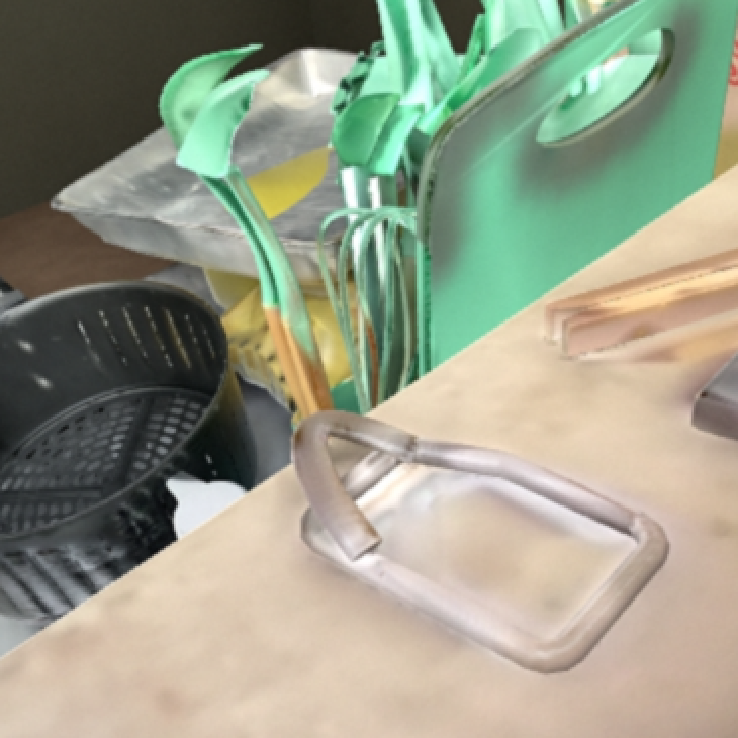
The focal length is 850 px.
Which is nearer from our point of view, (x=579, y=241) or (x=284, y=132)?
(x=579, y=241)

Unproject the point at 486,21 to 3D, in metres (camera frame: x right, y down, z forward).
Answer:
(0.052, -0.154, 0.368)

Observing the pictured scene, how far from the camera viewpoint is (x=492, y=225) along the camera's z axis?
27.9 centimetres

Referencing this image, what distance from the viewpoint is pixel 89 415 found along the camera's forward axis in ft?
2.191

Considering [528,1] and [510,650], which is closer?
[510,650]

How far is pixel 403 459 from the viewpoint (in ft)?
0.473

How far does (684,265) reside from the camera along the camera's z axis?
0.571 ft

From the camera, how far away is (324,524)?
129 millimetres

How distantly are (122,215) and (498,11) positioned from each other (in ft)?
1.172

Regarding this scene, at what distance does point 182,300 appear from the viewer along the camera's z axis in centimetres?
59.7

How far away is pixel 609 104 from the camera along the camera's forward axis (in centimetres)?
38.3

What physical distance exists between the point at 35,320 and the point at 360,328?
319mm

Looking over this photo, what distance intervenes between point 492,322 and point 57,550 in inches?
11.64

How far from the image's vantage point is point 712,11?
0.313m

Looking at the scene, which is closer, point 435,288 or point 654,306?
point 654,306

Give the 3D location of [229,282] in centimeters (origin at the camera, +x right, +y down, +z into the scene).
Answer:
(-11.8, -7.4, 72.3)

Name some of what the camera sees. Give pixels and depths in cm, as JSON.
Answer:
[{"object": "wooden clothes peg", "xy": [597, 318], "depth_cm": 16.1}, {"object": "black air fryer basket", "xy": [37, 383], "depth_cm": 64.9}]

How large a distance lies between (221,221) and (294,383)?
0.304 meters
